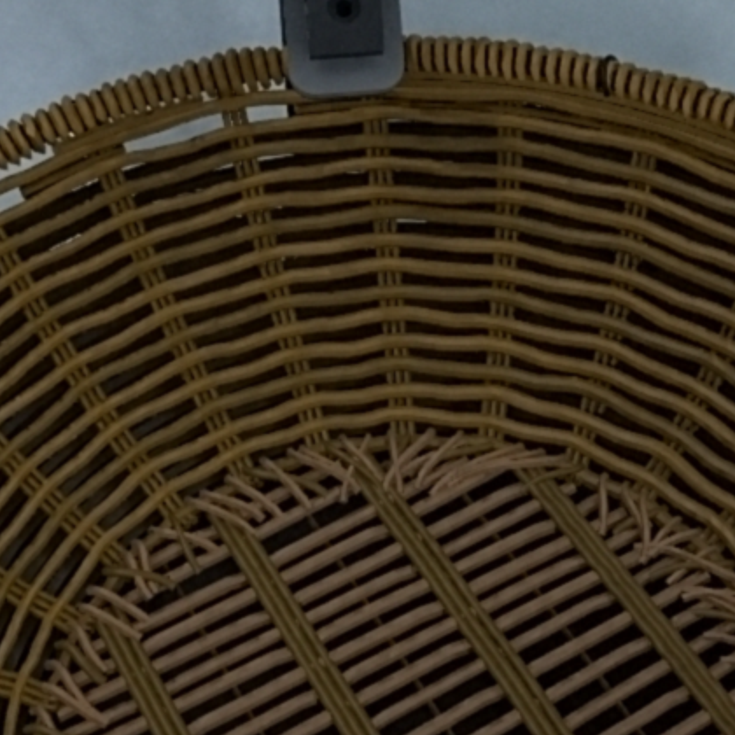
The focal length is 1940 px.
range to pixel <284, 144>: 40 cm
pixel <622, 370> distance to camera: 40 cm
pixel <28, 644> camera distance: 37 cm
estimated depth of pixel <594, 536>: 38 cm
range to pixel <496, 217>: 41 cm
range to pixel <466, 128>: 41 cm
